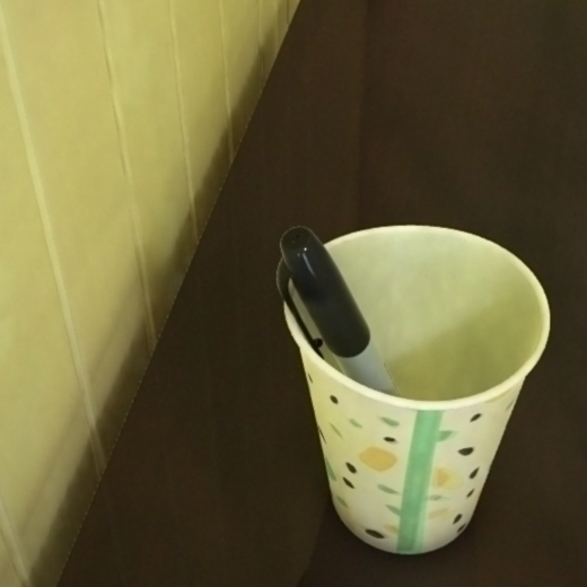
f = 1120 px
At what distance from the camera does pixel x=159, y=574 appear?
=> Close to 443 mm.
Pixel x=312, y=296 is it farther from camera than pixel x=73, y=551?
=> No.
What's the 3D distance pixel x=312, y=296 to pixel x=73, y=551?
=> The distance is about 158 mm.
Checking: how far is pixel x=427, y=99 from my camera right now?
=> About 660 mm from the camera.
What's the distance to pixel x=279, y=2 from the camera position?
=> It's roughly 799 mm from the lens.
What's the distance from my viewpoint to pixel x=321, y=400?
=> I'd estimate 399 mm.
